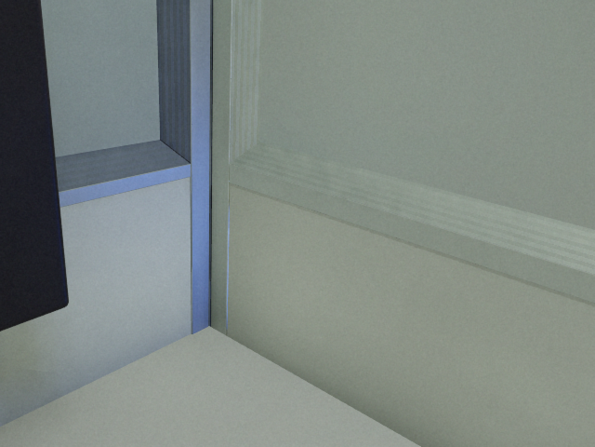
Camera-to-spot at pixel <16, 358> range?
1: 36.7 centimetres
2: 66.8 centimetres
1: 36.7 centimetres
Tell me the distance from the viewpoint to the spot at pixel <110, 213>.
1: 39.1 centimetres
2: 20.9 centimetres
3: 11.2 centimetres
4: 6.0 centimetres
1: 39.1 centimetres
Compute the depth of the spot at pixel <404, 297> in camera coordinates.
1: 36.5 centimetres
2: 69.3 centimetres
1: 36.5 centimetres
